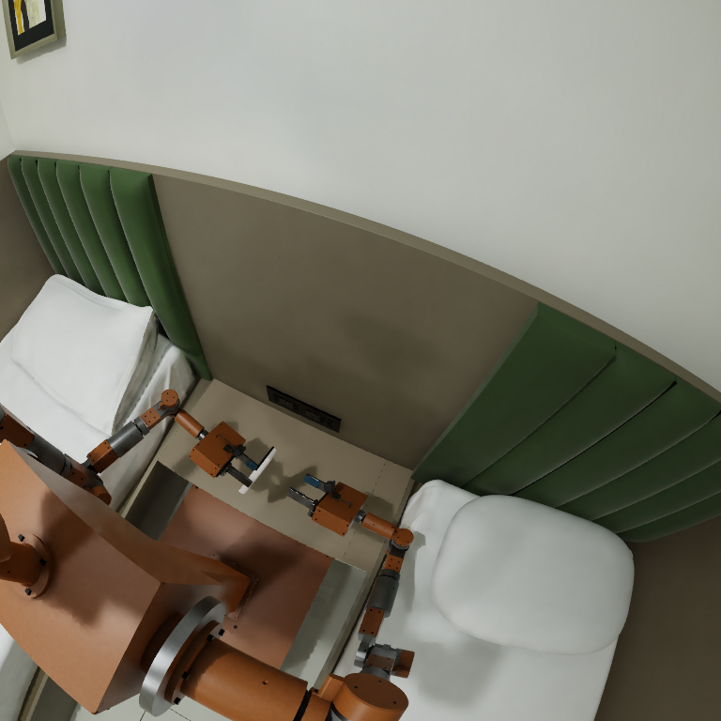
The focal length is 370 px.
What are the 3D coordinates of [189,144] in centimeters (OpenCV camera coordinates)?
(-33.9, -42.9, 58.5)

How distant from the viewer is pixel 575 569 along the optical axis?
766 millimetres

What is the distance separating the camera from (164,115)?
545 millimetres

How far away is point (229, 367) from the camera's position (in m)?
1.183

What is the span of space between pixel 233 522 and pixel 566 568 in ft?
3.441

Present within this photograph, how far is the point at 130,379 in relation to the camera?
963mm

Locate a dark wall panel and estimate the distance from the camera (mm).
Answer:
(332, 422), 1151 mm

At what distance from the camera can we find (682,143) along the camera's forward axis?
274 mm

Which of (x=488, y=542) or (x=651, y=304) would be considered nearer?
(x=651, y=304)

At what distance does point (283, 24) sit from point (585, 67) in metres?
0.406

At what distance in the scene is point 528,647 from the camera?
0.666 m

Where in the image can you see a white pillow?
[68, 340]

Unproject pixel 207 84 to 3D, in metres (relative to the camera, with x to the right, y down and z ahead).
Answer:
(-0.264, -0.477, 0.471)

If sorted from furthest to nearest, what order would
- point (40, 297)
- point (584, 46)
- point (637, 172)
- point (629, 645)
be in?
point (40, 297) > point (629, 645) > point (637, 172) > point (584, 46)

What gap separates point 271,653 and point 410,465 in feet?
2.608

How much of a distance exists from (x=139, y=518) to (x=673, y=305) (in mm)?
1587

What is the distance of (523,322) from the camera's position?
57.6 centimetres

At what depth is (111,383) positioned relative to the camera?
92.7cm

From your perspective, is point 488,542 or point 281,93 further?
point 488,542
